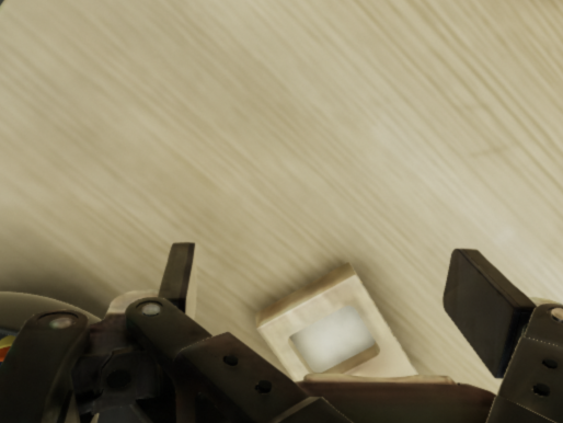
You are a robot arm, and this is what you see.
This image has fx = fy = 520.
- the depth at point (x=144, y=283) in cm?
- ~24.7 cm.
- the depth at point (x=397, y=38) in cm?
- ~22.0 cm.
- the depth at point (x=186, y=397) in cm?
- ~9.5 cm.
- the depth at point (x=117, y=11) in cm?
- ~20.4 cm.
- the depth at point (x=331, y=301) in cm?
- ~24.4 cm.
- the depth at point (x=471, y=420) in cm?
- ~9.3 cm.
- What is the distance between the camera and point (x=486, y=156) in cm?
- ~24.2 cm.
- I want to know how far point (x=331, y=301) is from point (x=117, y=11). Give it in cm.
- ~15.6 cm.
